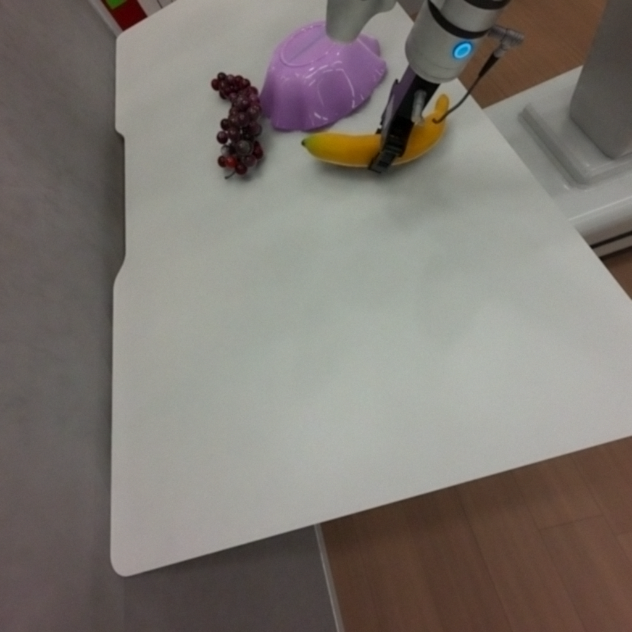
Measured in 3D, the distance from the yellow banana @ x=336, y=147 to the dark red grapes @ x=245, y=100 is 180 mm.
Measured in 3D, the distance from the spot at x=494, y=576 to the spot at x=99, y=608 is 886 mm.
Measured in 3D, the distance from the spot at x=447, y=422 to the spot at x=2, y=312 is 491 mm.
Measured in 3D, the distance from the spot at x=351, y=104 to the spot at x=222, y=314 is 370 mm.
